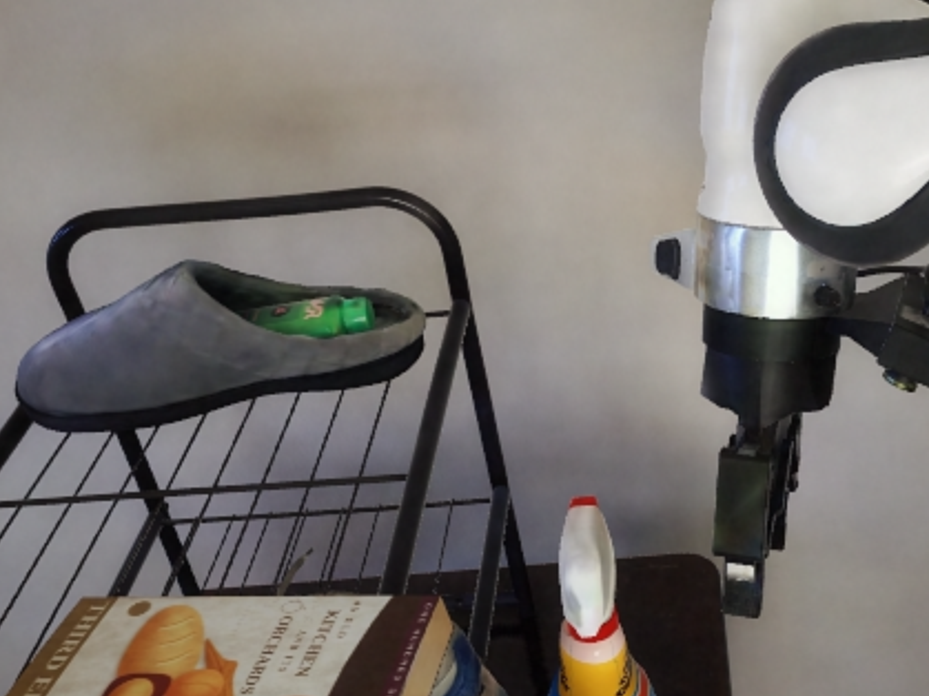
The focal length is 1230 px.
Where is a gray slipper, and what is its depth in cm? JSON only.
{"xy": [78, 380], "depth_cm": 77.9}
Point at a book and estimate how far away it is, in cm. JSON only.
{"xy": [167, 674], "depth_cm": 57.8}
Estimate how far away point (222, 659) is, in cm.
58.2
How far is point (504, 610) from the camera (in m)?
1.077
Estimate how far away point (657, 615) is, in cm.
105.5
